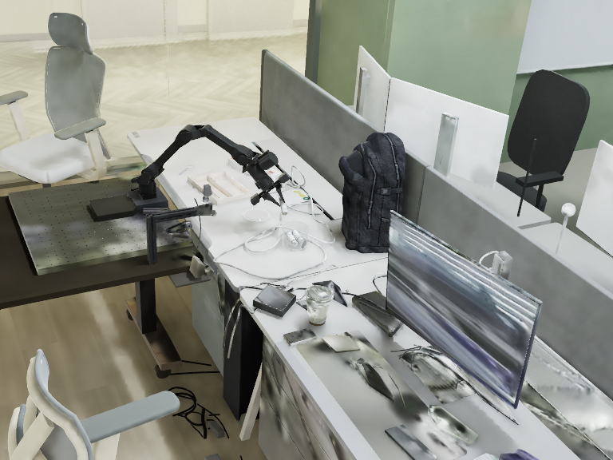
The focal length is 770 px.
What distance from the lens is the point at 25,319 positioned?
12.396 feet

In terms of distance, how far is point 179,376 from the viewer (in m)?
3.486

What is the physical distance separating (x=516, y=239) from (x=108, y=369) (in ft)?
6.407

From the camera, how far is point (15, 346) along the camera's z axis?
359.4cm

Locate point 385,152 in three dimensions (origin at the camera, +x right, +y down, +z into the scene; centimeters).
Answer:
(30.7, -30.4, 299.1)

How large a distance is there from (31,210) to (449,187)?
171.8 centimetres

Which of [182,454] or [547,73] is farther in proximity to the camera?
[547,73]

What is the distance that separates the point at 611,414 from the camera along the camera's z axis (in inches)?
89.26

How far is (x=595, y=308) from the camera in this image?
228.4 centimetres

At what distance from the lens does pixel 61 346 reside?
361.5 centimetres

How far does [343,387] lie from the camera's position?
240.9cm

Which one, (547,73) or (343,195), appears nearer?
(343,195)

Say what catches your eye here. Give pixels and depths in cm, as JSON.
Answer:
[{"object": "wooden tray", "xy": [225, 182], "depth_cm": 361.8}, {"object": "computer monitor", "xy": [430, 278], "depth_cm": 240.5}, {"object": "black backpack", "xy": [369, 214], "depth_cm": 307.6}, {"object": "chair", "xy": [42, 164], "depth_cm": 428.9}]

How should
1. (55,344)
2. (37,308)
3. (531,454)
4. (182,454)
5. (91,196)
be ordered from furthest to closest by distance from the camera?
(37,308) → (55,344) → (91,196) → (182,454) → (531,454)

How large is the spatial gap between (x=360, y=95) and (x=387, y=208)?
1110 millimetres

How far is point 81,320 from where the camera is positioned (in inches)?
149.65

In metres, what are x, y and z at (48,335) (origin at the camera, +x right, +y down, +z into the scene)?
(-1.243, 0.505, 3.686)

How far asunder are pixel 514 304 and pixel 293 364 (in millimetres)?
754
